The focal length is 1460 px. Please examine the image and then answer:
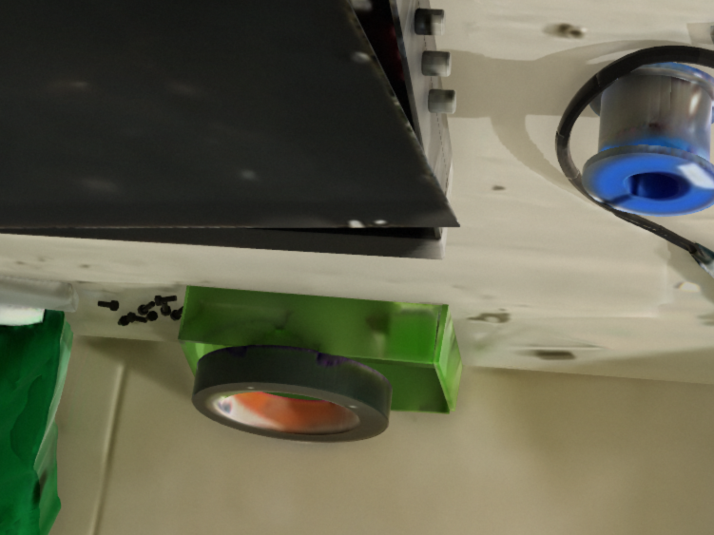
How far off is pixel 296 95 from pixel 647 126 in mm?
126

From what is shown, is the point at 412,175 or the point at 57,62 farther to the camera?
the point at 412,175

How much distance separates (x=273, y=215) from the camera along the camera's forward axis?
55.5cm

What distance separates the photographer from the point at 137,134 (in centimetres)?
50.5

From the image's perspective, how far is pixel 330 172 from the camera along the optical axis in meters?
0.514

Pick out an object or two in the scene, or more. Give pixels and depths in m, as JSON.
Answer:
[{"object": "blue solder spool", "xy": [654, 112], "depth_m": 0.504}, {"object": "black tape roll", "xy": [241, 372], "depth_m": 0.749}, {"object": "green tray", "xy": [368, 330], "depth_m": 0.752}]

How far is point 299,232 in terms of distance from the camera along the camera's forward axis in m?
0.572

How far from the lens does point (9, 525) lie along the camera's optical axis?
31.74 inches

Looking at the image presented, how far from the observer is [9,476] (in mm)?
804

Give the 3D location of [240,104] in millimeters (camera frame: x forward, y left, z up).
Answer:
(475, 37, 53)

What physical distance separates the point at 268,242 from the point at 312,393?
0.600 feet

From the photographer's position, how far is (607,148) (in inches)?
20.05

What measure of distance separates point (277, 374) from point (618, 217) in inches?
8.38

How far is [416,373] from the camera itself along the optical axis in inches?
33.14

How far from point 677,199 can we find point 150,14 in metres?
0.203

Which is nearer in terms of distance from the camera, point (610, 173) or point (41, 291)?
point (610, 173)

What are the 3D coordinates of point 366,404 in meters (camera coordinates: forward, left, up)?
(0.759, -0.005, -0.071)

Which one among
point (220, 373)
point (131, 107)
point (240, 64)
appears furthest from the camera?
point (220, 373)
